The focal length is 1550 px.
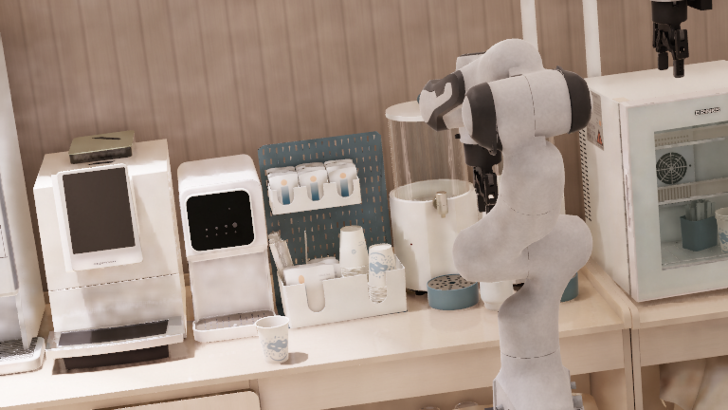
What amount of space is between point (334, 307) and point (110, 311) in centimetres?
50.6

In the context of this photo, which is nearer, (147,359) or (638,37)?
(147,359)

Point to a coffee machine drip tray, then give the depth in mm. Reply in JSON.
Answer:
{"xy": [69, 346], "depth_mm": 3395}

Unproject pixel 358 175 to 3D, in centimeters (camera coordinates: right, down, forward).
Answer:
(-1.2, -7.0, 365.4)

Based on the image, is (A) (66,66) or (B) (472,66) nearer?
(B) (472,66)

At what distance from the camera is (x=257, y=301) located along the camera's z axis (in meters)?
3.606

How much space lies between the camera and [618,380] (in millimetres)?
3482

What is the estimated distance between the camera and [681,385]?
11.890 ft

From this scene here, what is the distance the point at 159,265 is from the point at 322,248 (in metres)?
0.411

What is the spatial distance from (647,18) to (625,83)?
15.11 inches

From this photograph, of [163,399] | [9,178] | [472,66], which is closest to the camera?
[472,66]

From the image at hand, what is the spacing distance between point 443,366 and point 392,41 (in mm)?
905

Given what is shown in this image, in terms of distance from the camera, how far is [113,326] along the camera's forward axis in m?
3.499

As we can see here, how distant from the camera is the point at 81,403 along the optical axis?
10.801 ft

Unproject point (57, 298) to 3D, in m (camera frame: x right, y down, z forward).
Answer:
(-0.689, 0.210, 3.485)

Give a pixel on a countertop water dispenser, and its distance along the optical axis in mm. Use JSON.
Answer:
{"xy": [242, 274], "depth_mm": 3587}

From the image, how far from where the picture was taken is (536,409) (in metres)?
2.788

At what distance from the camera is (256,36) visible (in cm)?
380.9

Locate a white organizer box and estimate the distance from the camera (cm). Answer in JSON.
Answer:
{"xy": [354, 295], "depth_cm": 354.2}

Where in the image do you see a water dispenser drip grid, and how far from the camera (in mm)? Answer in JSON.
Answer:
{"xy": [236, 320], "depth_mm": 3554}

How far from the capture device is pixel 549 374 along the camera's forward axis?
2.832 m
